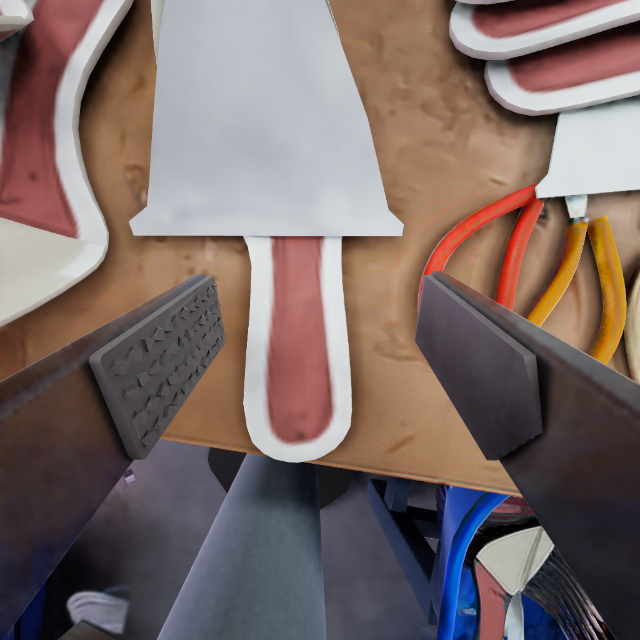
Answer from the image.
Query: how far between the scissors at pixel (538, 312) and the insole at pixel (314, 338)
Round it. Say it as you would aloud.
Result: Twelve centimetres.
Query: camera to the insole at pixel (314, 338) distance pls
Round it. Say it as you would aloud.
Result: Fourteen centimetres.
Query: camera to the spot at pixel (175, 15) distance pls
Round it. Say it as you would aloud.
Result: Ten centimetres.
